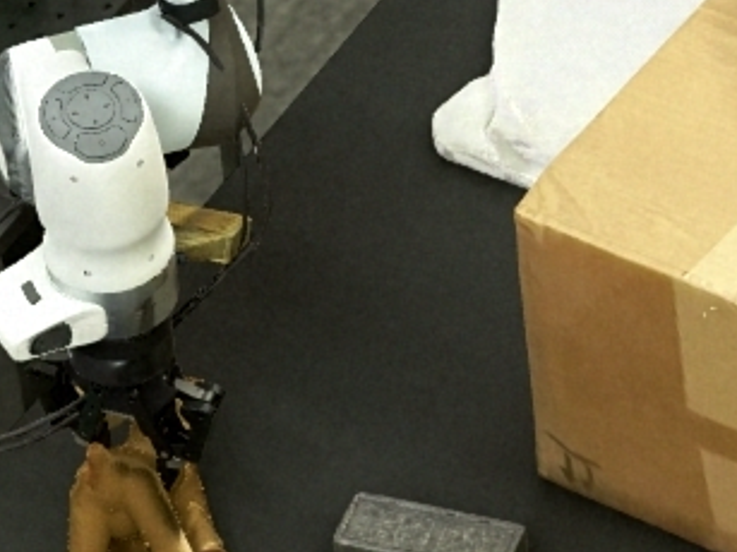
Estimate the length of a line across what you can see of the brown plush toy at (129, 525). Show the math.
Physical size ≈ 10.7 cm
Endpoints: (69, 517), (218, 537)
Size in pixels = √((218 - 69)² + (537 - 517)²) = 150 px
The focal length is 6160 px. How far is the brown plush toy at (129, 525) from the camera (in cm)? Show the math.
Distance = focal length × physical size / size in pixels = 6160 × 10.7 / 150 = 439.4 cm
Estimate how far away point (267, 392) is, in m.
4.397
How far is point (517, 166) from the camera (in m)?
4.509
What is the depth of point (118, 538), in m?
4.262
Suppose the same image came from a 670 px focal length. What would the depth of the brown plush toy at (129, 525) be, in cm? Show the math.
Distance = focal length × physical size / size in pixels = 670 × 10.7 / 150 = 47.8 cm
